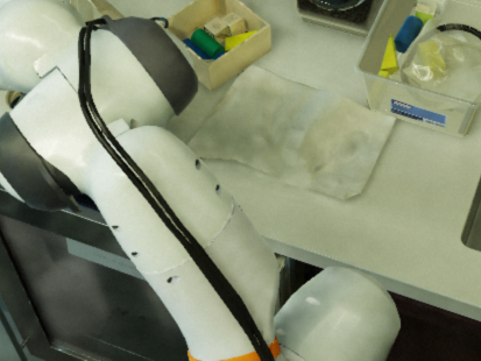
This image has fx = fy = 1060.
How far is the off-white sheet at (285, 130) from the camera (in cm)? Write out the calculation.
True size: about 26.9 cm
Edges: (216, 106), (374, 163)
Apparent size = sqrt((374 - 216)^2 + (163 - 106)^2) = 168 px
Depth = focal length * true size / apparent size = 1060 * 26.9 / 168 = 169.7 cm
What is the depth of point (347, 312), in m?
1.009
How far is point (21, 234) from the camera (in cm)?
185.7
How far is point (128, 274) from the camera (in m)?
1.785
